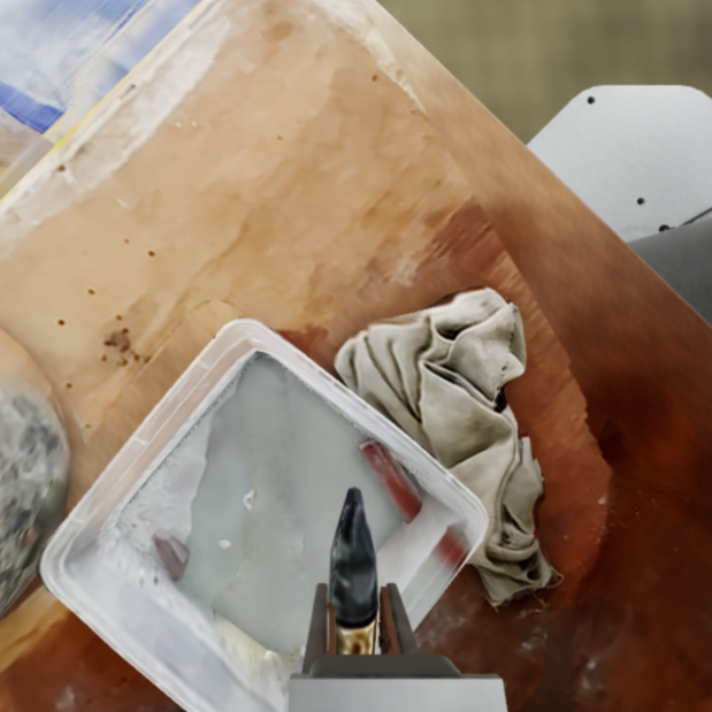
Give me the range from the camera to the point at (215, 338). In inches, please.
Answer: 7.7
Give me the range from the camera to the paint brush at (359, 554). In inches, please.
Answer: 5.4
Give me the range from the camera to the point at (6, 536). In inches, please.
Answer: 7.4
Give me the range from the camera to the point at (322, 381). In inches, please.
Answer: 7.9
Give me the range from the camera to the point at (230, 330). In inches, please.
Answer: 7.7
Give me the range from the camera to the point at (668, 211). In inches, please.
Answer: 24.8
